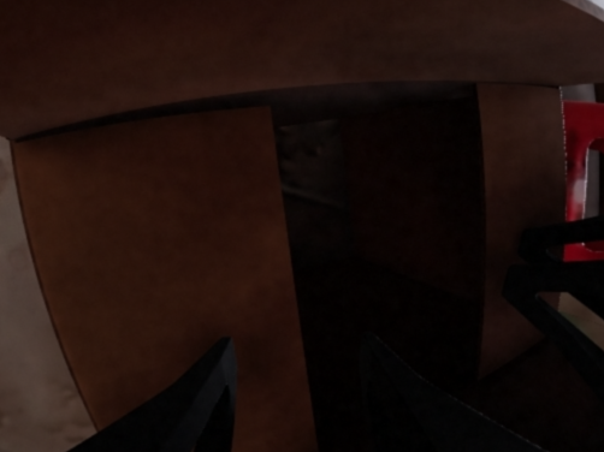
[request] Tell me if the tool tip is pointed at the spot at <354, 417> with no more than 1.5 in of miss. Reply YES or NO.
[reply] NO
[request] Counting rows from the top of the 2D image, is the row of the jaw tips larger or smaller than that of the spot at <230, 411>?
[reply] The row number is smaller for the jaw tips.
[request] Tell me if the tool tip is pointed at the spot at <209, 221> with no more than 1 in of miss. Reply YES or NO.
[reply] NO
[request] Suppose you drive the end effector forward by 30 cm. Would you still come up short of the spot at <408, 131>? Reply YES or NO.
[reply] NO
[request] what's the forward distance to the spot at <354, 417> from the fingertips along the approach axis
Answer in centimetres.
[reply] 3.4 cm or so.
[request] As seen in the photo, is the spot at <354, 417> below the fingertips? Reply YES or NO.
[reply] YES.
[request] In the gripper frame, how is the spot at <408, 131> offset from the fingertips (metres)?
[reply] Go 0.095 m right, 0.025 m up and 0.225 m forward.
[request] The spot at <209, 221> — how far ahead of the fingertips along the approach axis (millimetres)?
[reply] That'd be 18 mm.
